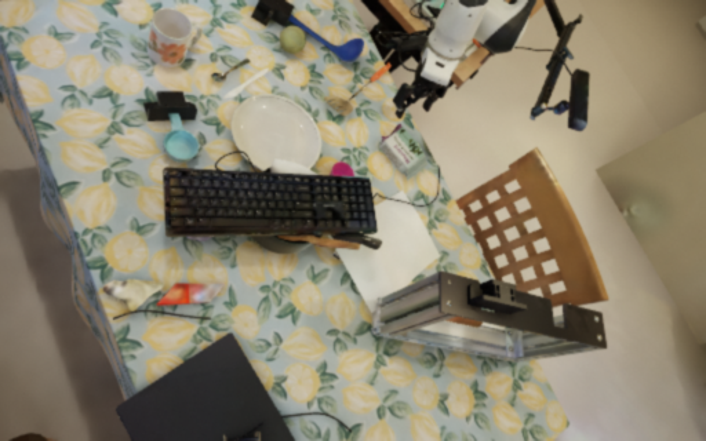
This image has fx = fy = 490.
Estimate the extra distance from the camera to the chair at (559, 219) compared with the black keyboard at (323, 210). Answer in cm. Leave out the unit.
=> 24.9
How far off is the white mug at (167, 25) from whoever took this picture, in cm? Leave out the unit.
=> 110.3
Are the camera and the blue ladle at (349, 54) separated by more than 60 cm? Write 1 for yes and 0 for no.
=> 1
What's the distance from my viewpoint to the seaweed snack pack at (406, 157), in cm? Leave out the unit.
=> 129.6
